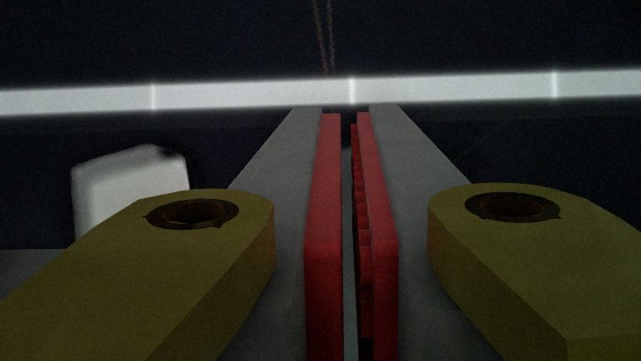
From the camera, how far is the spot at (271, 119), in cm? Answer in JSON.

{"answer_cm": 12.4}

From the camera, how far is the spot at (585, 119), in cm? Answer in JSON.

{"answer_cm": 12.1}

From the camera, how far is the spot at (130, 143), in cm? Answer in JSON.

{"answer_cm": 12.4}

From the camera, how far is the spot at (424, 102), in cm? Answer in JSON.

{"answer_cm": 12.3}

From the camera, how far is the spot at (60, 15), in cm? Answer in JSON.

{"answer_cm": 12.7}

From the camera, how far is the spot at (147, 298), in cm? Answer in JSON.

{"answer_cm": 3.1}

